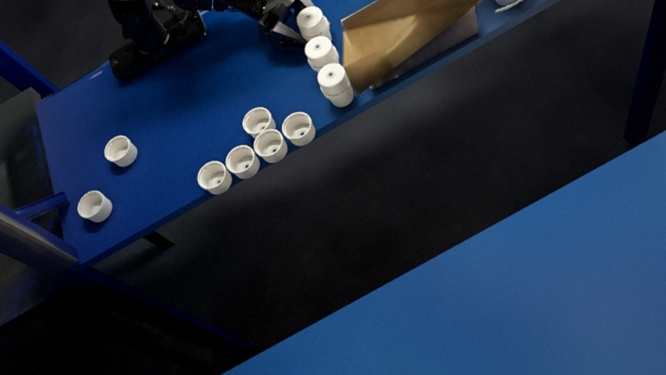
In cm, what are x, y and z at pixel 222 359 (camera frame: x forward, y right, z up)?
(167.0, -30.3, -47.3)

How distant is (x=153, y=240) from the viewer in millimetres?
1813

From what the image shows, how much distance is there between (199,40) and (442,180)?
31.82 inches

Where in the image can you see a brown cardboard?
(413, 30)

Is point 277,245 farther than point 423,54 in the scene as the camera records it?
Yes

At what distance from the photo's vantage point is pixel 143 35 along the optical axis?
1.123 metres

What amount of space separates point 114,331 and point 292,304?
0.524 metres

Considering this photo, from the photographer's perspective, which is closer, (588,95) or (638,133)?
(638,133)

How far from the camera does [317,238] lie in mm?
1741

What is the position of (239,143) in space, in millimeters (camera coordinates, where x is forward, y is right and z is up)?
(1049, -160, 76)

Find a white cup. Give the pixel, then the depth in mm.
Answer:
(125, 153), 1115 mm

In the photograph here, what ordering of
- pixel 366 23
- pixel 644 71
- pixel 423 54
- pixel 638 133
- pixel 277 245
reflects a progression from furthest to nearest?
pixel 277 245
pixel 638 133
pixel 644 71
pixel 423 54
pixel 366 23

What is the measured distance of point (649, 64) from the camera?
1284mm

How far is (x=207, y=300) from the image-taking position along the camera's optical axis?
176.3 centimetres

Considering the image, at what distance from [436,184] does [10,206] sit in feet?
3.441

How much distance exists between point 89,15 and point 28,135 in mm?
1423

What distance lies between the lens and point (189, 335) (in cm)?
141.2

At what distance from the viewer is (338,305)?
1.635 metres

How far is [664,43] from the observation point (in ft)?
4.049
